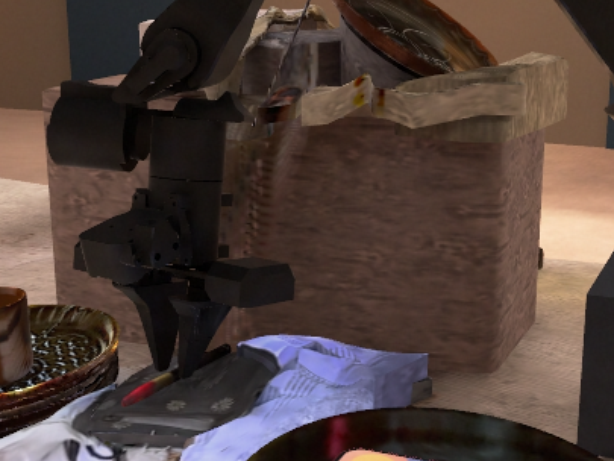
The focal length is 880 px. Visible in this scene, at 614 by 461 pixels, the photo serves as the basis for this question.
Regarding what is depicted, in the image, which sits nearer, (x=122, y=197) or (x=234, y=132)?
(x=234, y=132)

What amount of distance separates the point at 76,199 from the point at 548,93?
47.9 cm

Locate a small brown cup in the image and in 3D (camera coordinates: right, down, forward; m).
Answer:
[2, 337], at (-0.238, 0.084, 0.713)

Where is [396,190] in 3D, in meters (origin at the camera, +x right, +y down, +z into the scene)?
(0.080, -0.036, 0.789)

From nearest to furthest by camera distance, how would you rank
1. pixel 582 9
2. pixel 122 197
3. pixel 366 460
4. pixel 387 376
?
pixel 366 460 → pixel 582 9 → pixel 387 376 → pixel 122 197

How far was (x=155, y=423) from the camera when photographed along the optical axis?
26.10 inches

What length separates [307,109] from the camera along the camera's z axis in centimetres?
76.7

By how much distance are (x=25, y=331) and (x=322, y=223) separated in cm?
27.1

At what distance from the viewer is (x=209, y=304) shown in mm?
664

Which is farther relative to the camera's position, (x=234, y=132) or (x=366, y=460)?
(x=234, y=132)

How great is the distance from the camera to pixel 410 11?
36.29 inches

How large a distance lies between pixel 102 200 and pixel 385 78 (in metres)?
0.311

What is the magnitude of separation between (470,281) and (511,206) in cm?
7.9

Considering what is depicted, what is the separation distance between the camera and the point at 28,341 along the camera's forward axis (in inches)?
29.03

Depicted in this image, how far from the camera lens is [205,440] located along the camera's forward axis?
627mm

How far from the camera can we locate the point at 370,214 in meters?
0.802

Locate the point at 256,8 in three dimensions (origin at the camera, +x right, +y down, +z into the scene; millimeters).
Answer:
(-37, -166, 662)

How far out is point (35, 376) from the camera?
29.00 inches
